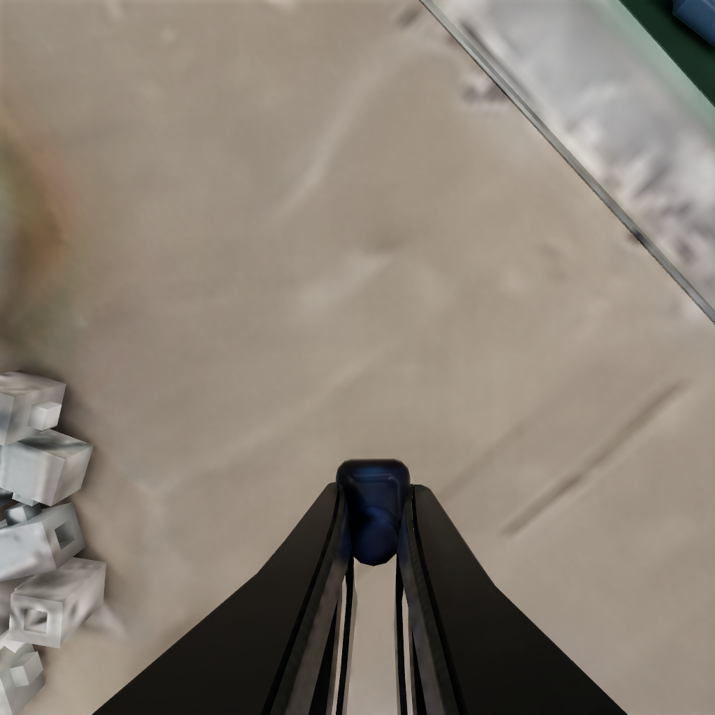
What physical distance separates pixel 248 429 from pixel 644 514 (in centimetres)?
13.6

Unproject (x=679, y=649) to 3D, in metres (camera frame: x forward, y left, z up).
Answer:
(0.170, -0.110, -0.100)

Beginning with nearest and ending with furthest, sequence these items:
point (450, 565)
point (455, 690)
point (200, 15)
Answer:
point (455, 690) → point (450, 565) → point (200, 15)

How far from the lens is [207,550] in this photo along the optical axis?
176mm

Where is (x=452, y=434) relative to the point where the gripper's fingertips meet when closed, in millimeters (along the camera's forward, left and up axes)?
(71, -29, 4)

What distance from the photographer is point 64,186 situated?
0.541 ft

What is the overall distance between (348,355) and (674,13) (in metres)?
0.14

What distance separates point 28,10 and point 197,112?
6.3 centimetres

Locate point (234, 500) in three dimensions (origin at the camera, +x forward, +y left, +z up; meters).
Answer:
(0.174, 0.043, -0.050)

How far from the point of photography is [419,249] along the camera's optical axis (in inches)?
6.32

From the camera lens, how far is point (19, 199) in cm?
16.6

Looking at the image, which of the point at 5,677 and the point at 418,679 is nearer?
the point at 418,679

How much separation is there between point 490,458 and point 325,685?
10.4cm

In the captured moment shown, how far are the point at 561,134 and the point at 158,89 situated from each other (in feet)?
0.42

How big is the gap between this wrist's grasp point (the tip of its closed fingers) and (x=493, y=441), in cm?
8.2

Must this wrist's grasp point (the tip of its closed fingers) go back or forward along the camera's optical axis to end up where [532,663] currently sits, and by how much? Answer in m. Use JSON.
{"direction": "back", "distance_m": 0.049}

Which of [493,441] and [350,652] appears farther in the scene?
[493,441]

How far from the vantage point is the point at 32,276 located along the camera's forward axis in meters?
0.17

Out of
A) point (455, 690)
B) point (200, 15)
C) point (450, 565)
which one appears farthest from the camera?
point (200, 15)

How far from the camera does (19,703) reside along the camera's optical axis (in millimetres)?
173

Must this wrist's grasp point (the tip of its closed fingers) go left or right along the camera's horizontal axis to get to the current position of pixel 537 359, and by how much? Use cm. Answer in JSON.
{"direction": "right", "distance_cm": 5.6}

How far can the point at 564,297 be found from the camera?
15.9 centimetres

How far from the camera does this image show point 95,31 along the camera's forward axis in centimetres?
15.9

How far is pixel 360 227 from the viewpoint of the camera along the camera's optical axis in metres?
0.16

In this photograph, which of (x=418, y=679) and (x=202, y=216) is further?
(x=202, y=216)

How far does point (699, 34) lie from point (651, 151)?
1.46 inches

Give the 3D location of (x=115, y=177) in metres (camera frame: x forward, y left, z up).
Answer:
(0.164, 0.080, 0.059)
